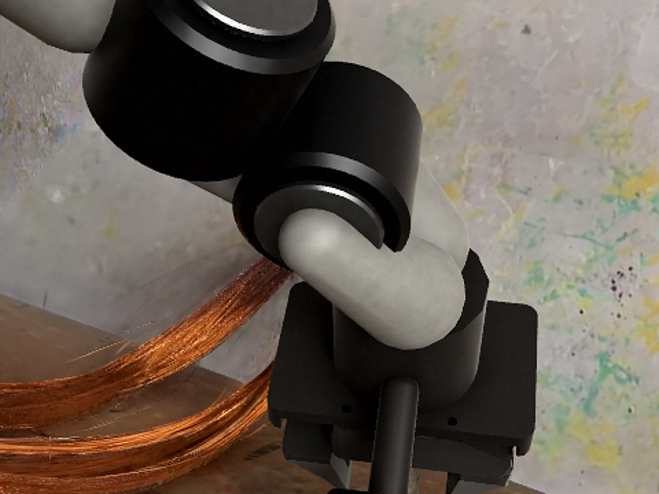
Query: How far away does the spot at pixel (x=382, y=244) sit from the point where this was shot? (Unit: centimetres) Leave out the unit.
Result: 35.5
Query: Estimate the distance that separates the spot at pixel (x=188, y=157) and the spot at pixel (x=391, y=417). (Unit: centimetres) Leave out the unit.
Result: 12.5
Query: Between the spot at pixel (x=188, y=157) and the spot at pixel (x=363, y=430), which is nearer the lens?
Result: spot at pixel (x=188, y=157)
Query: Find the distance between the spot at pixel (x=390, y=457) and the camera. (Unit: centimetres) Leave out the unit.
Result: 38.9
Query: how far away is the spot at pixel (x=391, y=417) from the camera in this shot
(Unit: centimetres) Leave out the unit.
Result: 39.6
Query: Quick one: depth of the spot at pixel (x=448, y=371)? (Unit: centimetres) Leave out the unit.
Result: 40.8
